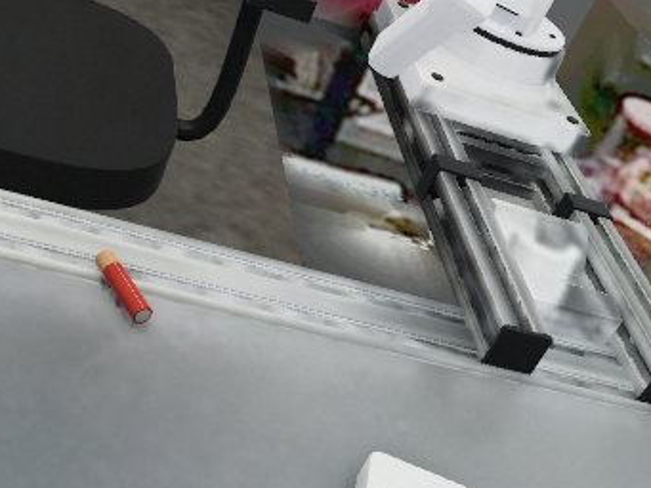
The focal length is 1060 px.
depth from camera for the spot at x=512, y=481 Approximately 49.9cm.
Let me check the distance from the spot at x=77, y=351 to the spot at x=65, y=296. Approximately 3.7cm.
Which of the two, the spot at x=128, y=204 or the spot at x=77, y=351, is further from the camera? The spot at x=128, y=204.
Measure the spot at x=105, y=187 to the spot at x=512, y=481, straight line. Approximately 74.3cm.
